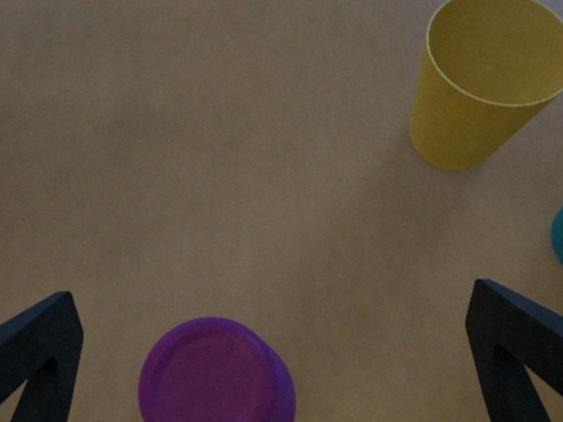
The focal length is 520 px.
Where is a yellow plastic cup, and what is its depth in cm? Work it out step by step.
Position in the image: (468, 114)
Opposite edges: (430, 19), (525, 125)
Apparent size = √((525 - 430)² + (125 - 19)²) = 142 px
Real size ≈ 7.7 cm
Depth = focal length × real size / apparent size = 520 × 7.7 / 142 = 28.2 cm
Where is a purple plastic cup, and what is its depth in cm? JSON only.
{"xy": [212, 401], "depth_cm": 20.2}
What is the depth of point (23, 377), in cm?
9.3
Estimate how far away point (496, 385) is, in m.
0.105
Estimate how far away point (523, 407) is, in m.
0.101
